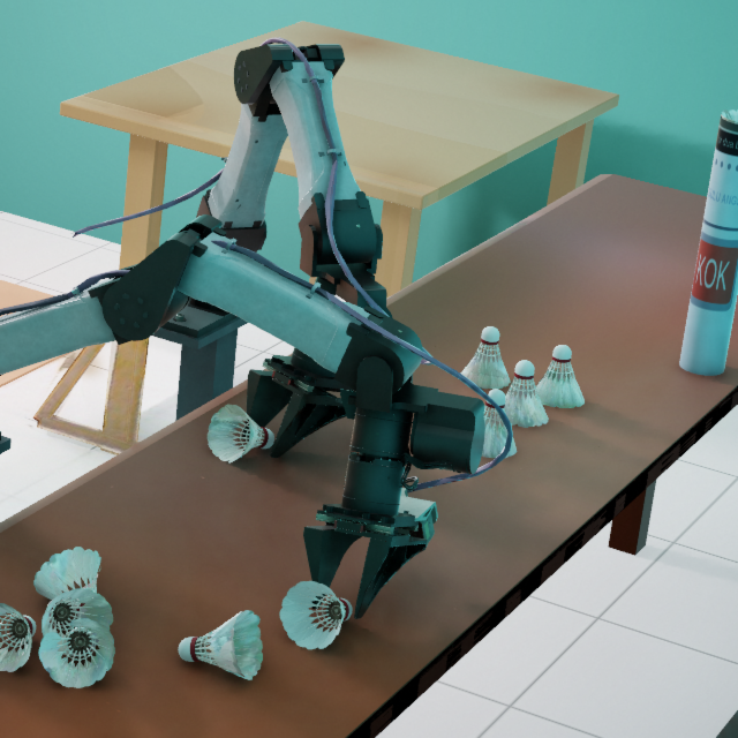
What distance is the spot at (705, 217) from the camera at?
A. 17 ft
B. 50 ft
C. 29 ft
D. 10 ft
D. 10 ft
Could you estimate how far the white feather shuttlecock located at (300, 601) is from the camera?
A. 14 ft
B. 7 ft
B. 7 ft
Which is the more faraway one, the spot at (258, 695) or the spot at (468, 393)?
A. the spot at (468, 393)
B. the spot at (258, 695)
A. the spot at (468, 393)
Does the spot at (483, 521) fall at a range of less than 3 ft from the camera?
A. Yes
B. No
B. No
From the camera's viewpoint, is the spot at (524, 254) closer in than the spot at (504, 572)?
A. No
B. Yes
A. No
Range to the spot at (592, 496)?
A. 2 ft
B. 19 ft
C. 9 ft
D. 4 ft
C. 9 ft
